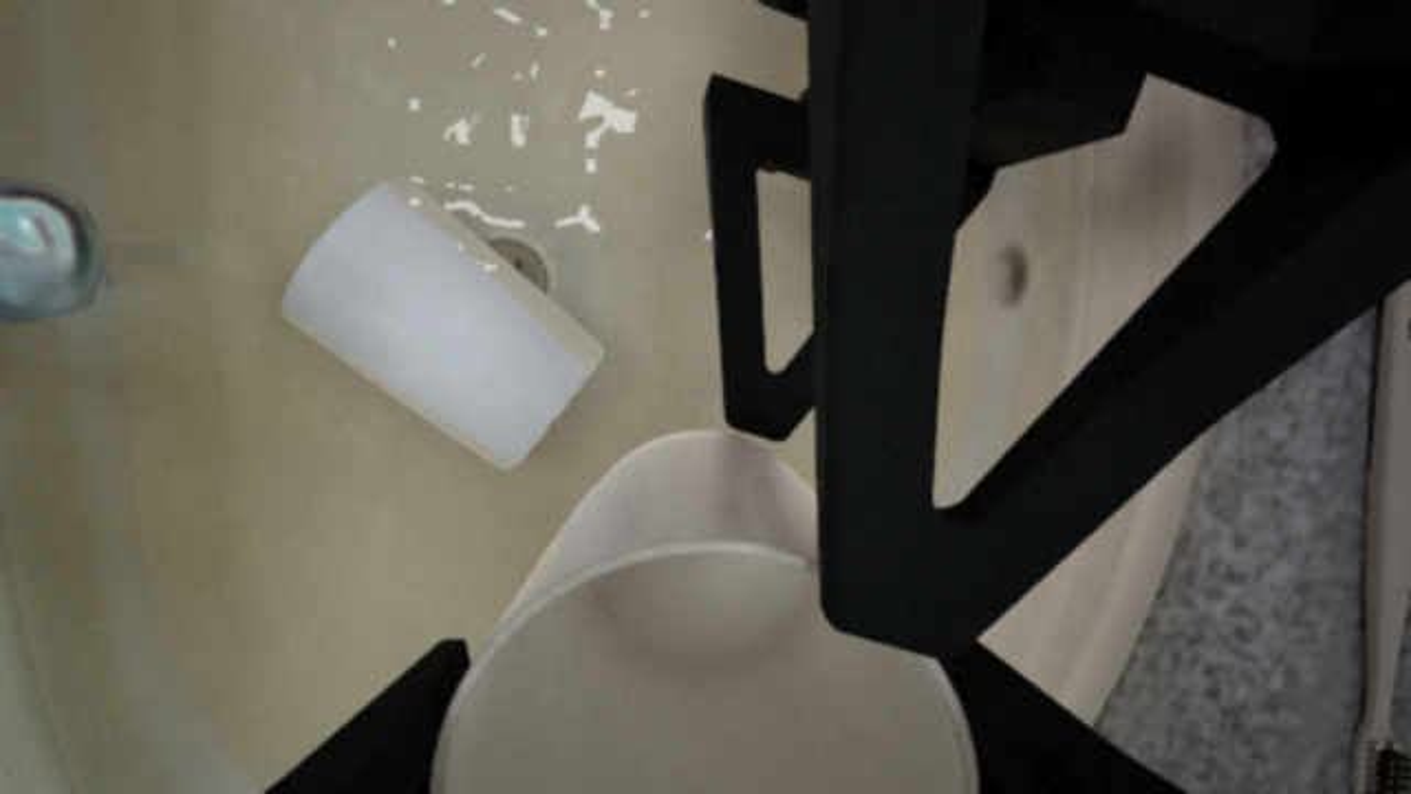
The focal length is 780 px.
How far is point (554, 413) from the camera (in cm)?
26.2
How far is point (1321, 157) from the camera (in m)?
0.068
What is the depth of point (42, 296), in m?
0.144
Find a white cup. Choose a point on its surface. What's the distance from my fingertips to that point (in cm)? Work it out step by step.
Where the fingertips would meet: at (700, 665), depth ~ 10.6 cm
White cup: at (477, 367), depth ~ 25.4 cm
Forward = object depth - fingertip depth = 25.4 - 10.6 = 14.8 cm
Right of the fingertips ~ -7.4 cm
Down from the fingertips ~ -4.6 cm
Total distance = sqrt(forward**2 + right**2 + down**2) = sqrt(14.8**2 + (-7.4)**2 + (-4.6)**2) = 17.2 cm
